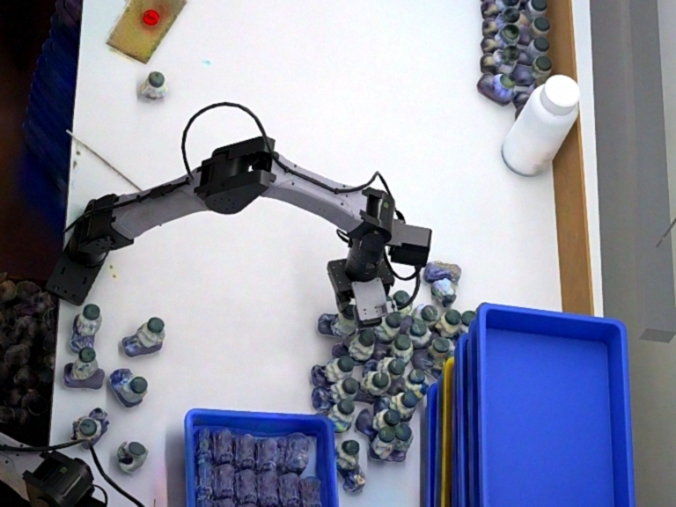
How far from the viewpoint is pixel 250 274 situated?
4.554 meters

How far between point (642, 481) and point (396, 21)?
38.02 inches

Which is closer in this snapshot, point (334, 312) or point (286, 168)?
point (286, 168)

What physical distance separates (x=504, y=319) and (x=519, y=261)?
1.504 feet

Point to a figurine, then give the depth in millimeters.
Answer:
[349, 468], 4381 millimeters

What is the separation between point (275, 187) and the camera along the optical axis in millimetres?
4184

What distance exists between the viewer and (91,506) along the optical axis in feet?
12.172

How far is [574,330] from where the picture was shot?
428.2 centimetres

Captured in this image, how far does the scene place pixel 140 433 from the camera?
435.7 centimetres

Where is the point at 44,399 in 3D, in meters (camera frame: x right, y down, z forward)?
(-0.516, 0.256, 4.640)

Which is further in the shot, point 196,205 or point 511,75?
point 511,75

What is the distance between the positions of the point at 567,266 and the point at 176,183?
0.784 m

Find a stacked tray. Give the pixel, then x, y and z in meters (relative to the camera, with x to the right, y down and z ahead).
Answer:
(569, 444), at (0.370, 0.305, 4.208)

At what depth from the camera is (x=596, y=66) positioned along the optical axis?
17.185ft

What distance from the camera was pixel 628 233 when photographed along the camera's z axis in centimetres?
489.6

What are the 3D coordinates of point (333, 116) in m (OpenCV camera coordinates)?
(-0.009, -0.247, 4.754)

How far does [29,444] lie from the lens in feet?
15.413

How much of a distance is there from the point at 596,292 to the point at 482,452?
700mm

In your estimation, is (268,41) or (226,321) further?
(268,41)
